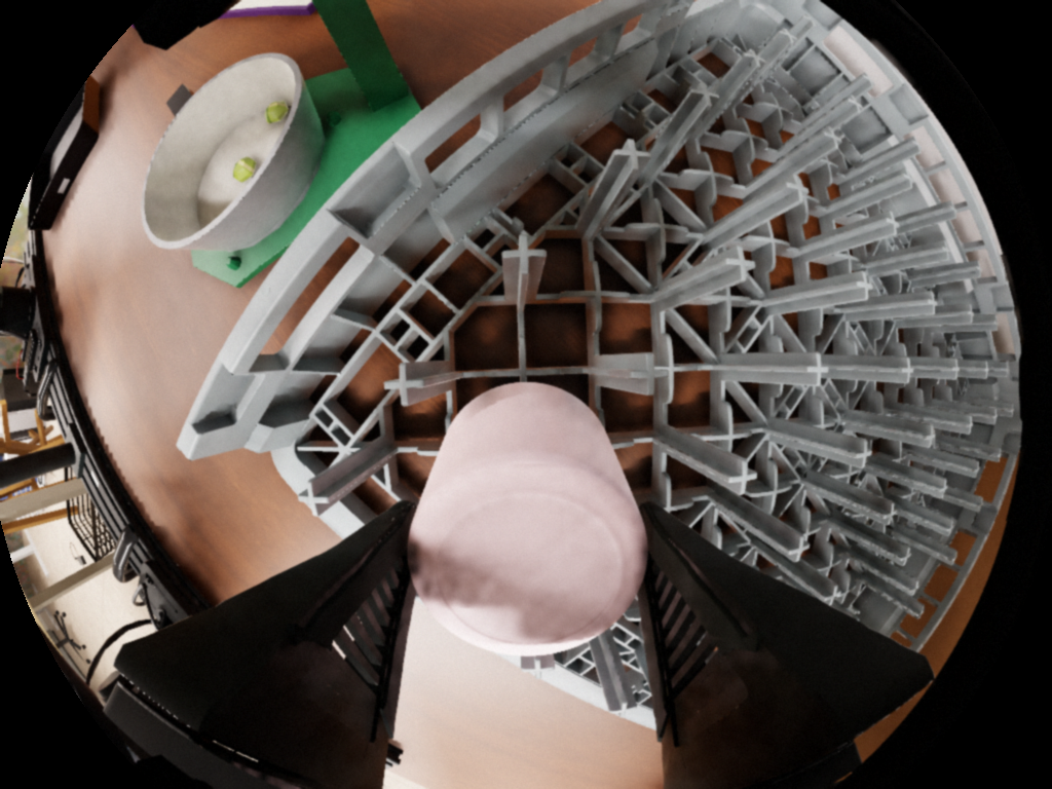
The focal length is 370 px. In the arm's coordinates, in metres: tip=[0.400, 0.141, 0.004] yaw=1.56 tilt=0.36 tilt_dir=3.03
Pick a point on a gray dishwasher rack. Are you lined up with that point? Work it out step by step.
Gray dishwasher rack: at (826, 116)
Spot straight below the gripper: (525, 503)
Error right in the picture ≈ 0.175 m
Error up in the picture ≈ 0.195 m
Picture right, in the arm's axes = (cos(yaw), sin(yaw)) = (cos(1.56), sin(1.56)) = (0.011, 1.000)
Picture up, in the arm's axes = (-sin(yaw), cos(yaw)) = (-1.000, 0.011)
Move = error right × picture right + error up × picture up = 0.175 × (0.011, 1.000) + 0.195 × (-1.000, 0.011) = (-0.193, 0.177) m
Goal = tip + move = (0.400, 0.141) + (-0.193, 0.177) = (0.207, 0.318) m
Distance to move = √((-0.193)² + 0.177²) = 0.262 m
Lined up (within 0.02 m)? 0.262 ≥ 0.02, so no
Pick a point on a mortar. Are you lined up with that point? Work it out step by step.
Mortar: at (202, 195)
Spot straight below the gripper: (525, 503)
Error right in the picture ≈ -0.236 m
Error up in the picture ≈ 0.173 m
Picture right, in the arm's axes = (cos(yaw), sin(yaw)) = (cos(1.56), sin(1.56)) = (0.011, 1.000)
Picture up, in the arm's axes = (-sin(yaw), cos(yaw)) = (-1.000, 0.011)
Move = error right × picture right + error up × picture up = -0.236 × (0.011, 1.000) + 0.173 × (-1.000, 0.011) = (-0.176, -0.234) m
Goal = tip + move = (0.400, 0.141) + (-0.176, -0.234) = (0.224, -0.093) m
Distance to move = √((-0.176)² + (-0.234)²) = 0.293 m
Lined up (within 0.02 m)? 0.293 ≥ 0.02, so no
